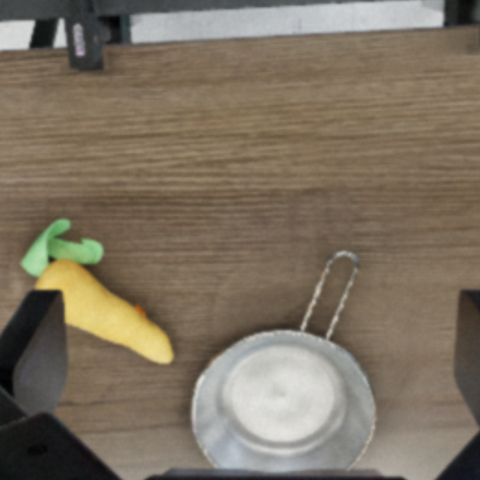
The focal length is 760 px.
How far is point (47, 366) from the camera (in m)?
0.15
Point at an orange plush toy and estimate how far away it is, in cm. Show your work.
Pixel: (119, 325)
Edge pixels: (39, 236), (159, 363)
Size in pixels = sqrt((159 - 39)^2 + (363 - 236)^2) = 175 px
Real size: about 12.8 cm
Distance from the camera = focal length * real size / size in pixels = 760 * 12.8 / 175 = 55.6 cm
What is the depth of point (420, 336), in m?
0.57
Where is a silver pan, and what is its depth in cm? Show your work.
Pixel: (294, 386)
Edge pixels: (199, 376), (353, 358)
Size in pixels = sqrt((353 - 199)^2 + (376 - 358)^2) = 155 px
Real size: about 11.3 cm
Distance from the camera = focal length * real size / size in pixels = 760 * 11.3 / 155 = 55.4 cm
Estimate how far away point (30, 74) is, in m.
0.53
